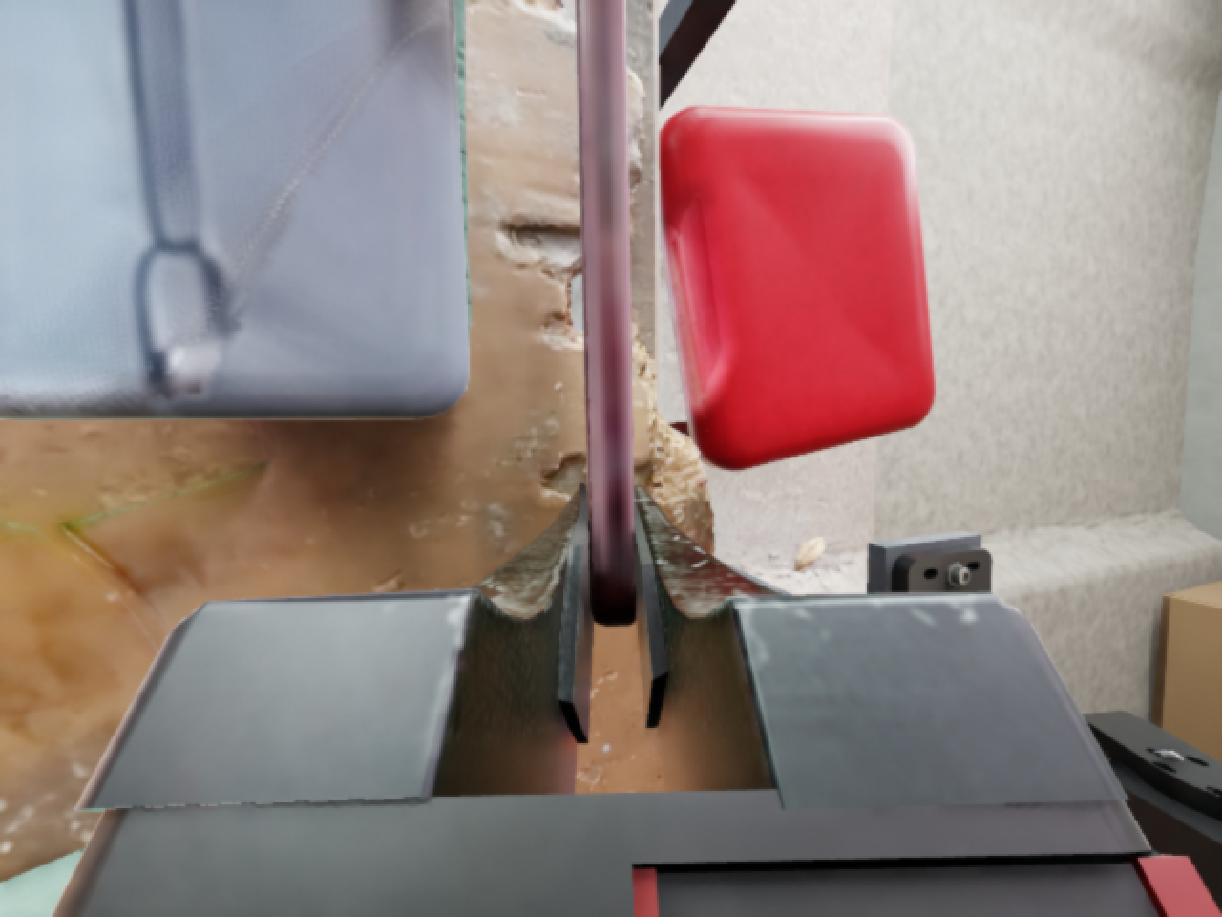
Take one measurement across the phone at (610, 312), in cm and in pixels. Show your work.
Physical span ~ 1.1 cm
Edge pixels: (582, 313), (632, 312)
Span in the image = sqrt((632 - 582)**2 + (313 - 312)**2) = 50 px
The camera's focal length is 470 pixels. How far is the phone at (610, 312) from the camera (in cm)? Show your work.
Depth = focal length * physical span / span in the image = 470 * 1.1 / 50 = 10.3 cm
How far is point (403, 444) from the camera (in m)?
0.180
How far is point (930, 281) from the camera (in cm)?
125.1
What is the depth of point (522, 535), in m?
0.198
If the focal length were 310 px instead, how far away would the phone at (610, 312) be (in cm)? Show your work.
Depth = focal length * physical span / span in the image = 310 * 1.1 / 50 = 6.8 cm
